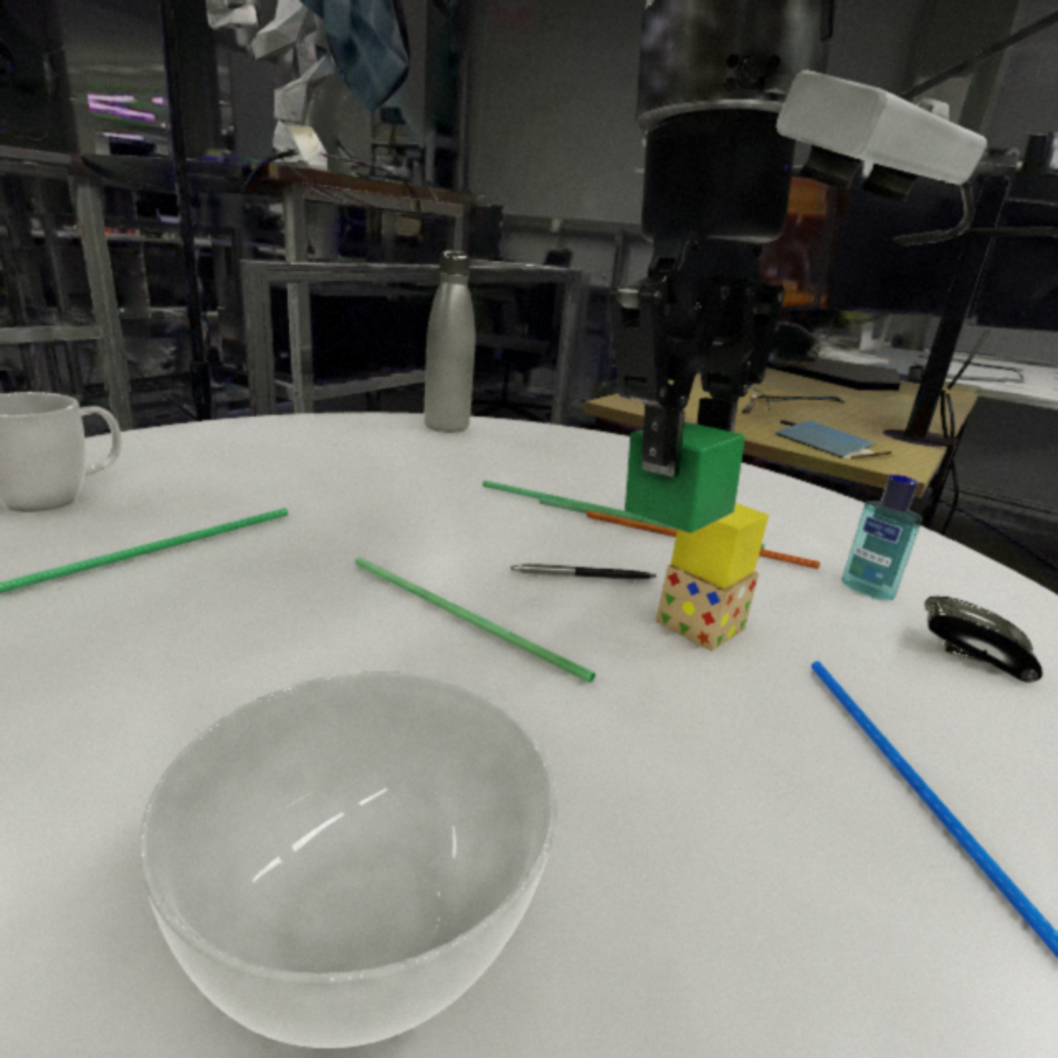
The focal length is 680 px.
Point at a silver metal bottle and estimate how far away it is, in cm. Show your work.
Pixel: (458, 334)
Opposite edges: (446, 432), (453, 274)
Size in the image = √((453 - 446)² + (432 - 274)²) = 158 px
Real size ≈ 22.1 cm
Depth = focal length · real size / size in the image = 680 · 22.1 / 158 = 95.1 cm
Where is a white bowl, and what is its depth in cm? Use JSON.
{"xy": [293, 850], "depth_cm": 31.3}
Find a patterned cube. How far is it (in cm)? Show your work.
Pixel: (683, 602)
Opposite edges: (661, 595), (748, 614)
Size in the image = √((748 - 661)² + (614 - 595)²) = 89 px
Real size ≈ 7.4 cm
Depth = focal length · real size / size in the image = 680 · 7.4 / 89 = 56.5 cm
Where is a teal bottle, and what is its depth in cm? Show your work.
Pixel: (893, 548)
Opposite edges: (866, 594), (894, 509)
Size in the image = √((894 - 866)² + (594 - 509)²) = 89 px
Real size ≈ 8.5 cm
Depth = focal length · real size / size in the image = 680 · 8.5 / 89 = 64.9 cm
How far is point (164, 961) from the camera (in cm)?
27.7
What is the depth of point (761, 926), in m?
0.316
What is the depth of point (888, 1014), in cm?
28.5
